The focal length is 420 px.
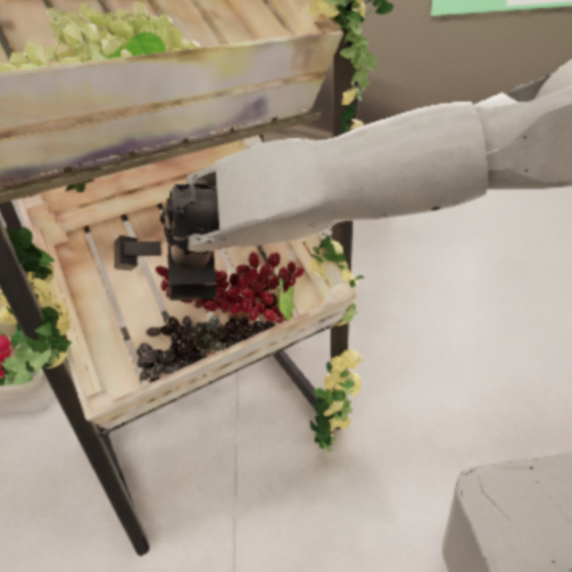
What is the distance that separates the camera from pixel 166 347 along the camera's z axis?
2.430 ft

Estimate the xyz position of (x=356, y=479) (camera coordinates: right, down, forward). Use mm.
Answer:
(158, 417, 961)

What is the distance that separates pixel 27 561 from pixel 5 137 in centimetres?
86.8

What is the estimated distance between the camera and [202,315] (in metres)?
0.772

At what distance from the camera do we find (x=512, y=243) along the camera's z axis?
1.713 metres

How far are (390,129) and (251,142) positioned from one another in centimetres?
45.1

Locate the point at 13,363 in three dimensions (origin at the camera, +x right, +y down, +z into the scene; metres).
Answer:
(-0.753, 0.201, 1.202)

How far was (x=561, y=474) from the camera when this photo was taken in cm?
68.1

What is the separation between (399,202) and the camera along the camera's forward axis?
403mm

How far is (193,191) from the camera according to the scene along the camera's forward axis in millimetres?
472

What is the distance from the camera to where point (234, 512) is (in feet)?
3.038

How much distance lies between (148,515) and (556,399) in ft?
3.332

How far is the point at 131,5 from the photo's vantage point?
1.986 feet

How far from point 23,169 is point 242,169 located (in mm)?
230

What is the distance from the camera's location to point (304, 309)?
80.5 centimetres

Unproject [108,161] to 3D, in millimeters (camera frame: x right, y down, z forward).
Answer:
(-212, -154, 496)

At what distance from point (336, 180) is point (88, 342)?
0.536m
